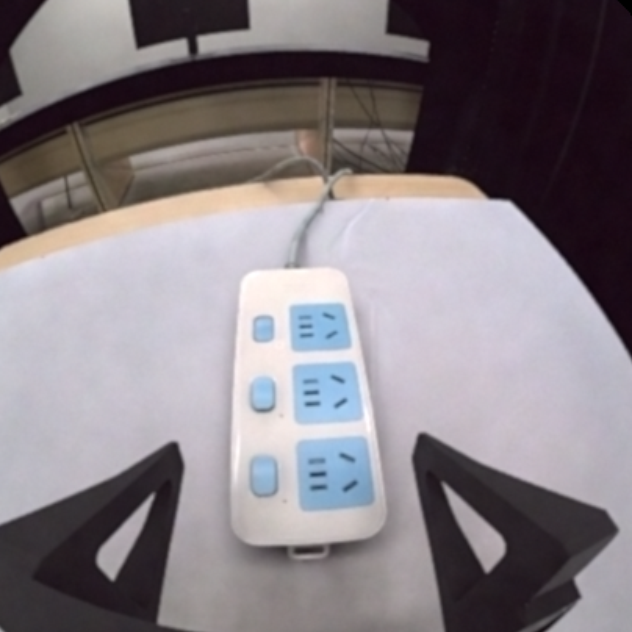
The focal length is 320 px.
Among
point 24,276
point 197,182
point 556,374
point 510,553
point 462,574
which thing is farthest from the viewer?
point 197,182

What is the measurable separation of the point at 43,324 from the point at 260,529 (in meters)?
0.26

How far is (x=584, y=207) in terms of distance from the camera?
80.6 centimetres

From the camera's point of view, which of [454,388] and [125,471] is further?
[454,388]

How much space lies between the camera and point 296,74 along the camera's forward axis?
1.09 m

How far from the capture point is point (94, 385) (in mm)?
183

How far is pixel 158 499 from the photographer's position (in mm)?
88

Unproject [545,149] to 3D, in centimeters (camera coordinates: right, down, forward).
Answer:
(88.7, -64.2, 89.8)

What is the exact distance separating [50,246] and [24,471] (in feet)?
1.07

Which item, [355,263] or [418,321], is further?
[355,263]

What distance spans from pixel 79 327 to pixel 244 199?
252 mm

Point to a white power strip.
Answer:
(310,485)

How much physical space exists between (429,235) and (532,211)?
1152 mm

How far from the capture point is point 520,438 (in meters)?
0.17

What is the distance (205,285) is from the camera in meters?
0.25

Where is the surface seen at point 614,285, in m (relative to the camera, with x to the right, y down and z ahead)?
(0.996, -0.116, 0.742)

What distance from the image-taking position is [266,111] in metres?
1.32

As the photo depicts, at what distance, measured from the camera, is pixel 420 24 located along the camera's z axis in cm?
89.9
